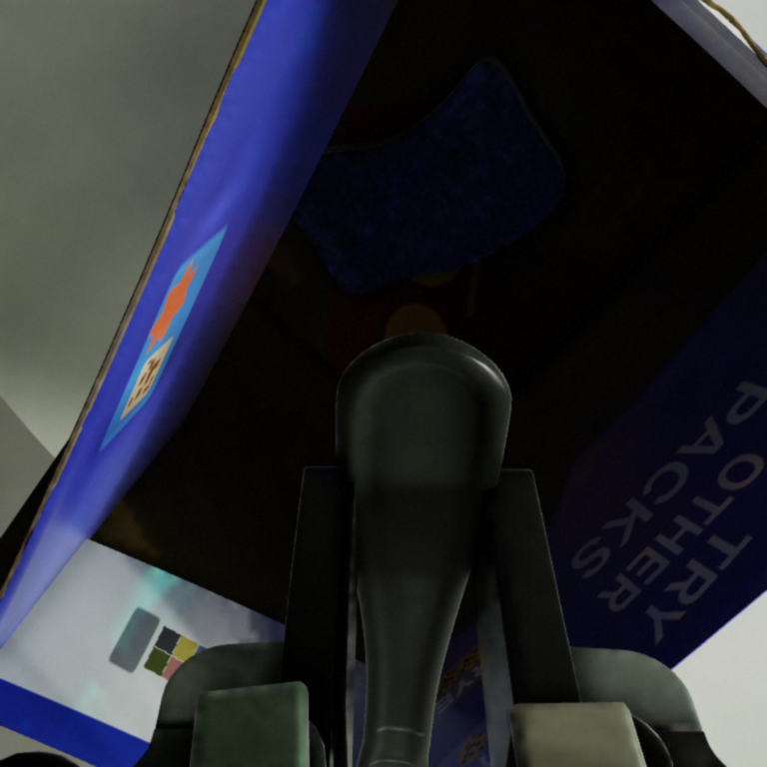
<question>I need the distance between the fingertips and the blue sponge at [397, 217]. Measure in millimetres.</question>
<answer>285 mm</answer>
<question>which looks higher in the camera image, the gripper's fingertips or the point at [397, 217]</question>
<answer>the point at [397, 217]</answer>
